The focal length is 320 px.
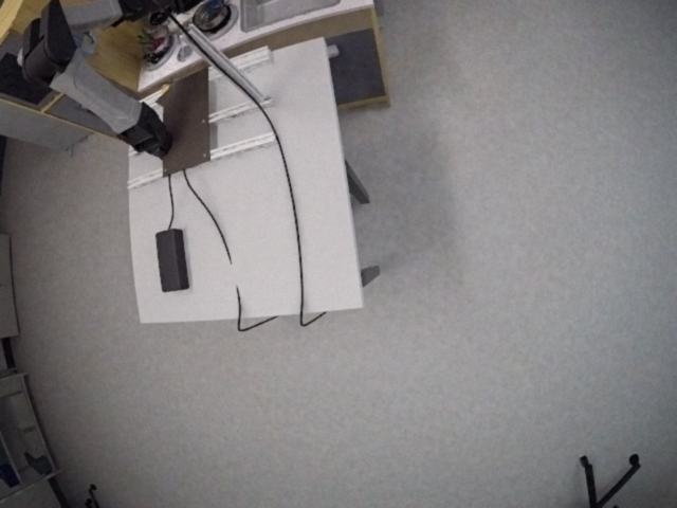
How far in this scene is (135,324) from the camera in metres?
1.451

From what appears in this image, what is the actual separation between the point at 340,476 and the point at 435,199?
126.0 cm

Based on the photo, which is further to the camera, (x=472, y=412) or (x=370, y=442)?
(x=370, y=442)

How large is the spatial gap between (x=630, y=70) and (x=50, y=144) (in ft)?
11.034

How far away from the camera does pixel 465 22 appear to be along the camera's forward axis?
110.0 cm

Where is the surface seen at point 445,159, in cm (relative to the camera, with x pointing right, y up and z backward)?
(40.4, 35.7, -113.5)

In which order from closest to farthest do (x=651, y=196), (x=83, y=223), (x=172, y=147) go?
(x=172, y=147)
(x=651, y=196)
(x=83, y=223)

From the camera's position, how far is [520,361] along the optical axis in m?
1.071

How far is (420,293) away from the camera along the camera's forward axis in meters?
1.157

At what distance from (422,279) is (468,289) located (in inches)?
6.93

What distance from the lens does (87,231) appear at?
5.080ft

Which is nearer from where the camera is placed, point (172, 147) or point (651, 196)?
point (172, 147)

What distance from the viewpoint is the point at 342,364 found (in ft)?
3.999

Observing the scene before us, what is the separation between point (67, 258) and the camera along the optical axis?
1604 millimetres

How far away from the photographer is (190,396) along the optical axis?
1.378 m

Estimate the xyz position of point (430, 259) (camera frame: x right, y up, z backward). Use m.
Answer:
(0.335, -0.021, -1.150)

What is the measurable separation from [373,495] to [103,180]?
7.257 ft
